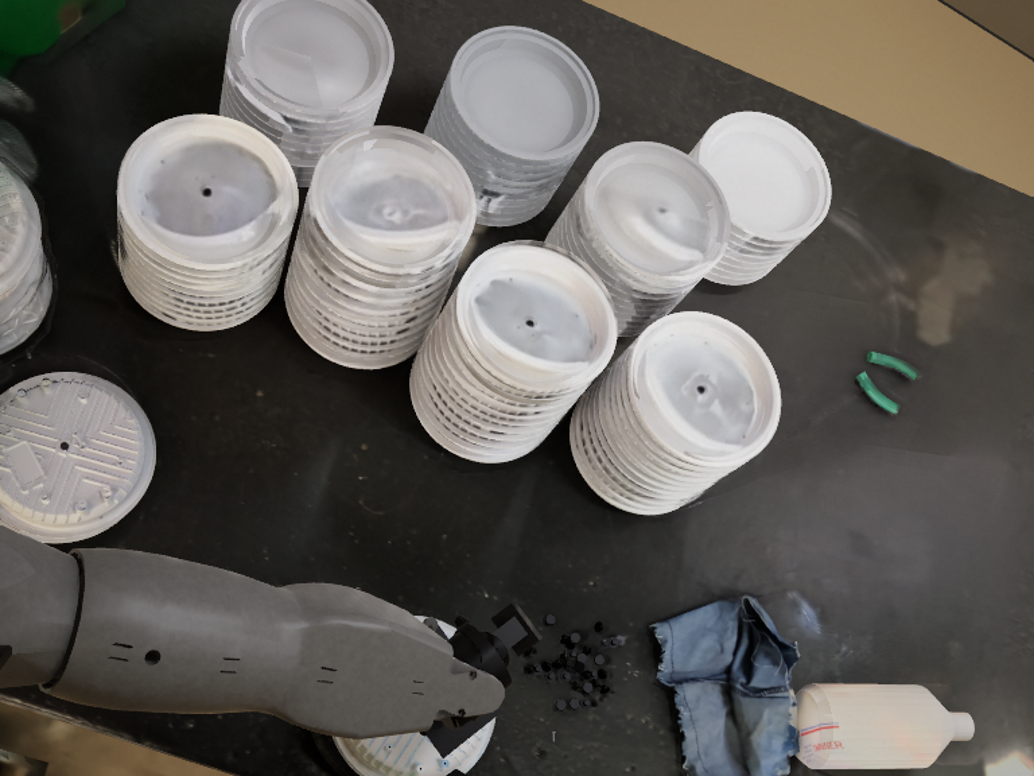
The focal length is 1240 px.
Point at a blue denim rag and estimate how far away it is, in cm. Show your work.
Position in the image: (711, 650)
Opposite edges: (672, 699), (791, 680)
Size in pixels = sqrt((791 - 672)**2 + (699 - 680)**2) = 121 px
Physical size ~ 12.7 cm
Distance = focal length * physical size / size in pixels = 1240 * 12.7 / 121 = 130.1 cm
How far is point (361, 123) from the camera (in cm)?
131.7
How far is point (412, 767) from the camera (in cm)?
117.0
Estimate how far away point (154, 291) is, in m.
1.232
